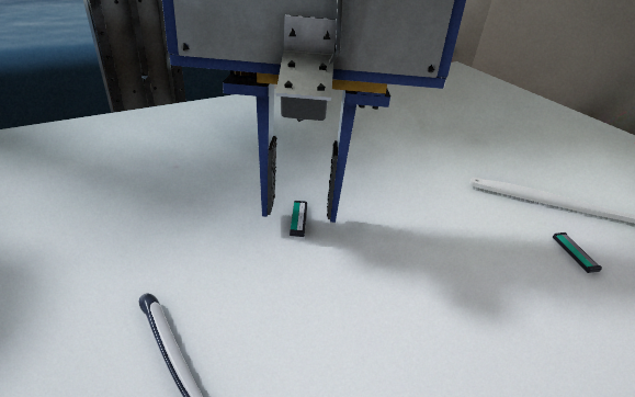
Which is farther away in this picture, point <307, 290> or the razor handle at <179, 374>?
point <307, 290>
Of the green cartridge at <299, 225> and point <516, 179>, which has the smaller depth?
green cartridge at <299, 225>
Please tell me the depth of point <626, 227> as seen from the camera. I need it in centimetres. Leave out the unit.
33.1
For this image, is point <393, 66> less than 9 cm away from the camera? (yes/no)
No
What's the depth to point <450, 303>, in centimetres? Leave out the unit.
25.2
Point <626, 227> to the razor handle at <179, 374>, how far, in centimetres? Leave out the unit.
35.5
